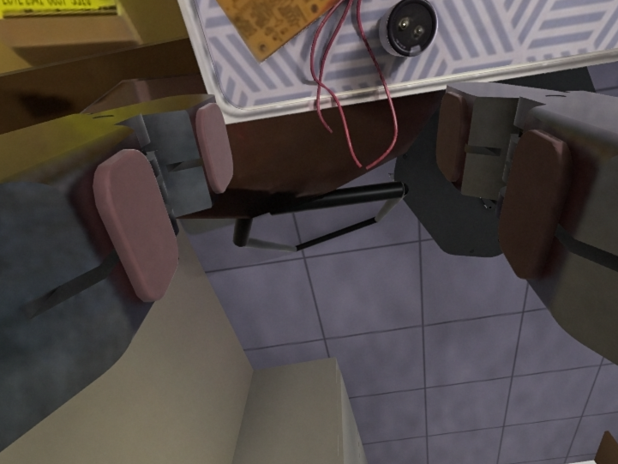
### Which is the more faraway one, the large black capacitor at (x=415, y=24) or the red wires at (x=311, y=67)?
the red wires

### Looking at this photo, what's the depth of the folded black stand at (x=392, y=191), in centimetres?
around 56.2 centimetres

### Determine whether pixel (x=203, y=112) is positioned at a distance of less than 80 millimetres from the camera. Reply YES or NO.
NO

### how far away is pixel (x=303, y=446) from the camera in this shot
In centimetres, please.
around 125.6 centimetres

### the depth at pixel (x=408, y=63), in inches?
around 10.1 inches

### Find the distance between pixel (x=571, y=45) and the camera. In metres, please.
around 0.240 metres

